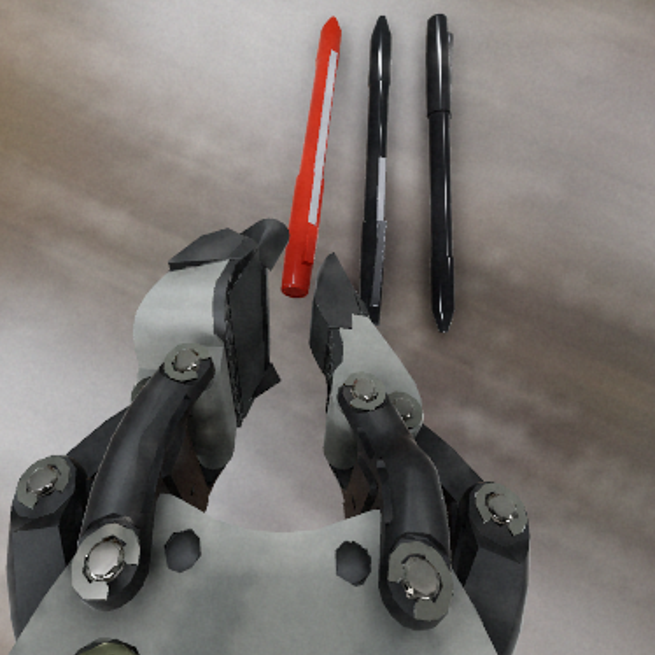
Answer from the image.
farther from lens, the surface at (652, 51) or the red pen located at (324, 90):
surface at (652, 51)
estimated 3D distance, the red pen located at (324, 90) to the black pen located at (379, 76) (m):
0.03
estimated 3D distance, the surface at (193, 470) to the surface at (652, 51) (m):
0.27
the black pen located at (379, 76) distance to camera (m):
0.18
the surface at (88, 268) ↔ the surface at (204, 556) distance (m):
0.16
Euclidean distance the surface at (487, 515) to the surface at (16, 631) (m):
0.08
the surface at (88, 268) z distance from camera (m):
0.18
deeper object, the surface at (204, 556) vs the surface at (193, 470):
surface at (193, 470)
